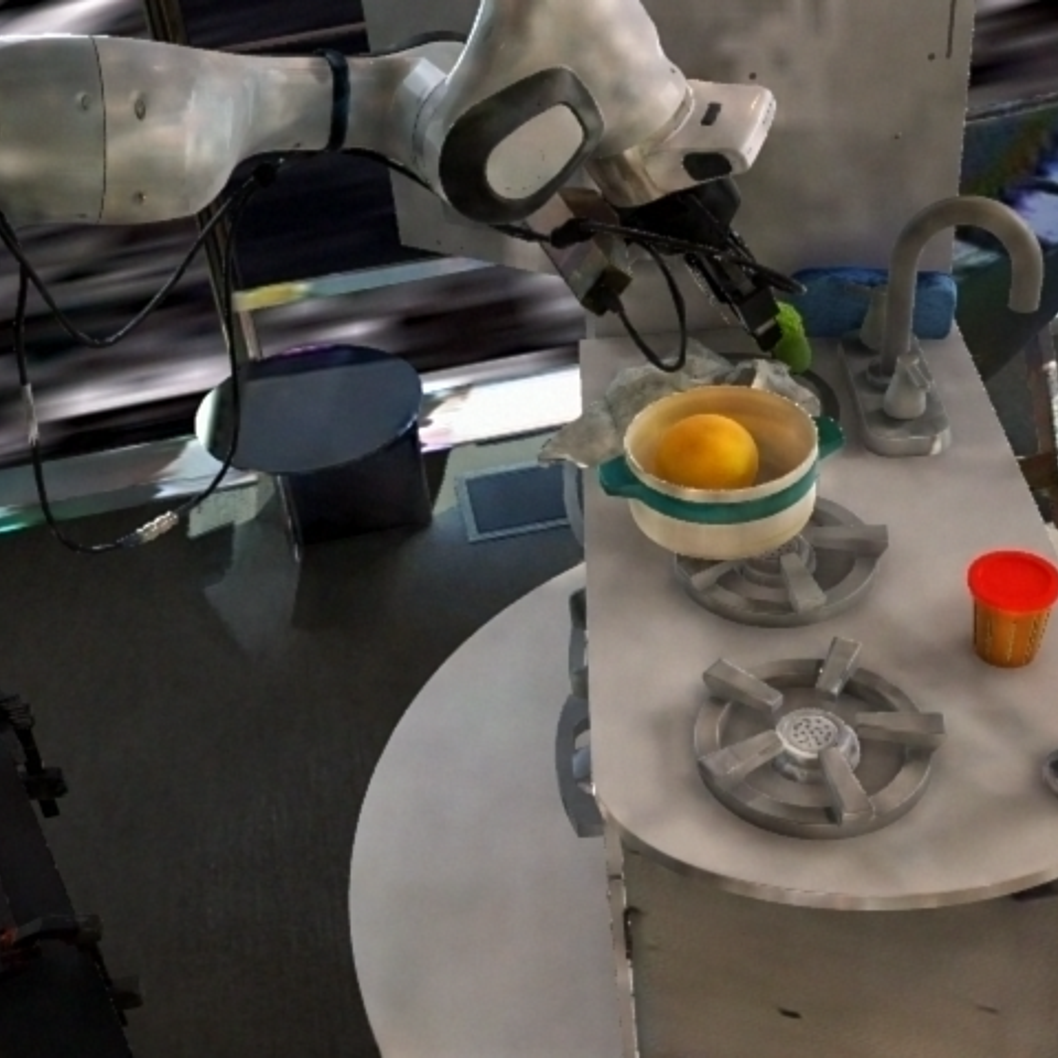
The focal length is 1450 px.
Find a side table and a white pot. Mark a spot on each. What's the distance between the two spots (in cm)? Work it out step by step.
Side table: at (305, 430), depth ≈ 276.4 cm
White pot: at (671, 527), depth ≈ 91.5 cm
Difference across the image ≈ 43.5 cm
Depth difference = 276.4 - 91.5 = 184.9 cm
Distance = √(difference across the image² + depth difference²) = √(43.5² + 184.9²) = 189.9 cm
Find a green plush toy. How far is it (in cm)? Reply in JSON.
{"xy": [792, 329], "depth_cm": 110.2}
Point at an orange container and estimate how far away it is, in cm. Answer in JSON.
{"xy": [999, 638], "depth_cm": 83.8}
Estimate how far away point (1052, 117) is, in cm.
197.5
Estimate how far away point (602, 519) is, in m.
1.017
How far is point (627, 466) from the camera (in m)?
0.931
